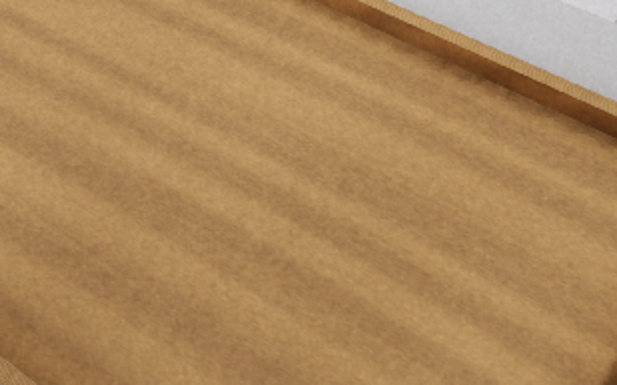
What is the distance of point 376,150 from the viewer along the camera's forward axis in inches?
15.58

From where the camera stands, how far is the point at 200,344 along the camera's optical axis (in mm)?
358

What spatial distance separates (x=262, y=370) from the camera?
348 mm

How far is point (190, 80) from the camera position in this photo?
1.426 ft

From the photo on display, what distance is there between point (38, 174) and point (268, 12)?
151 mm

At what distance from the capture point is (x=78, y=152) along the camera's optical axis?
0.420 m

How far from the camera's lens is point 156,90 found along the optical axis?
0.434 metres

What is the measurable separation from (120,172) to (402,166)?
0.142 m

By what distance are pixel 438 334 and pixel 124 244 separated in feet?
0.508

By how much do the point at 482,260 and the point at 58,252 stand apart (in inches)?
7.88

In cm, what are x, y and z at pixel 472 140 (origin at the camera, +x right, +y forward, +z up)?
(8.2, 39.1, 2.6)

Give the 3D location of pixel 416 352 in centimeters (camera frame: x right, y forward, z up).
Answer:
(4.7, 34.1, -6.9)

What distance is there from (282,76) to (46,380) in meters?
0.187

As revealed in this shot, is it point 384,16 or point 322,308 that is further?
point 384,16

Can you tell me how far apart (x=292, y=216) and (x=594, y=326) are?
147mm

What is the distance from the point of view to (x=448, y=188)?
14.93 inches

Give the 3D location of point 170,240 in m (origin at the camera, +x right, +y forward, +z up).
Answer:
(-0.065, 0.386, -0.022)

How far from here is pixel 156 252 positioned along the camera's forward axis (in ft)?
1.260

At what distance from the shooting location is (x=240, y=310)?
14.29 inches
